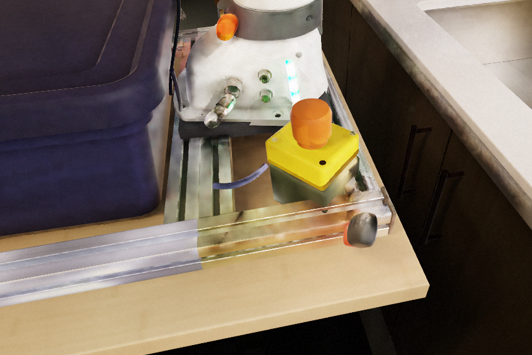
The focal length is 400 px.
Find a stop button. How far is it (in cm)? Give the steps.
Location: (323, 163)
Edge pixels: (310, 98), (313, 201)
Apparent size = sqrt((313 - 310)^2 + (201 - 98)^2) = 103 px
Actual size ≈ 11.2 cm
Depth = focal length * actual size / apparent size = 400 * 11.2 / 103 = 43.5 cm
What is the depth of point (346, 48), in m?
1.040
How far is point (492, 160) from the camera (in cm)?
45.9
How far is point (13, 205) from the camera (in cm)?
41.8
